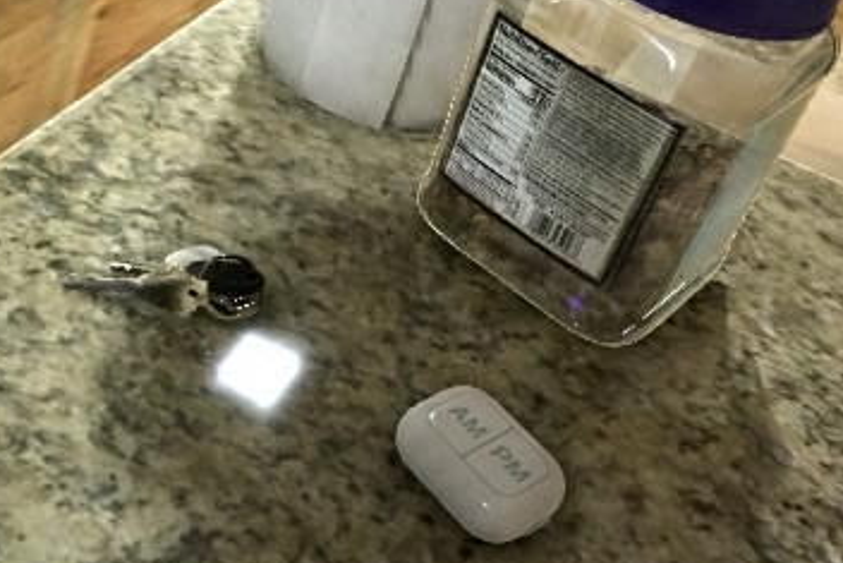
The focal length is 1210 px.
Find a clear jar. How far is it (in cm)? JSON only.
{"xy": [650, 111], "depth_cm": 45.1}
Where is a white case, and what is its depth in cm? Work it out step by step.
Location: (513, 499)
Edge pixels: (419, 404), (540, 525)
Size in pixels = √((540 - 419)² + (525 - 404)²) = 171 px
Physical size ≈ 5.9 cm
Depth = focal length × physical size / size in pixels = 1210 × 5.9 / 171 = 41.7 cm
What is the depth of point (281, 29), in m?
0.61
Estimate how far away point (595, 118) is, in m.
0.47
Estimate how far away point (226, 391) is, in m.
0.45
